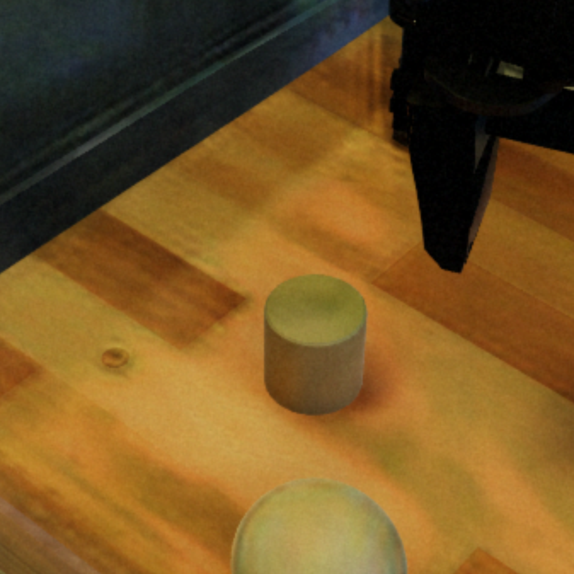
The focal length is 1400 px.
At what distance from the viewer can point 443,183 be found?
1.021 feet

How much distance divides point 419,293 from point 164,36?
18.2cm

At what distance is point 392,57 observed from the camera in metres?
0.525

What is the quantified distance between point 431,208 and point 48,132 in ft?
0.802

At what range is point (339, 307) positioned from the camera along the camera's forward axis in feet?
1.269

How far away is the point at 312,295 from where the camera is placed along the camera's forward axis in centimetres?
39.0

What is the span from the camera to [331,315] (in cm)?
38.4

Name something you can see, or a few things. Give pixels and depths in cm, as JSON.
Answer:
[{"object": "ball", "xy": [319, 569], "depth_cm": 30.7}, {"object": "small cylinder", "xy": [332, 353], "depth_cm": 38.0}]

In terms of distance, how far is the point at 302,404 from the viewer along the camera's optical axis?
15.52 inches

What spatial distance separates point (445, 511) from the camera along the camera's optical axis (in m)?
0.374

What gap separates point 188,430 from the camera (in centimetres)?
39.4

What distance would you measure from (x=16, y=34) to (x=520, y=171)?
0.594 ft

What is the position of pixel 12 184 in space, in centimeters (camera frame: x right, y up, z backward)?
(-10.1, 3.8, -52.6)

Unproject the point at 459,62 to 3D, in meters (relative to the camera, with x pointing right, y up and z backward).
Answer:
(0.037, 0.048, -0.297)
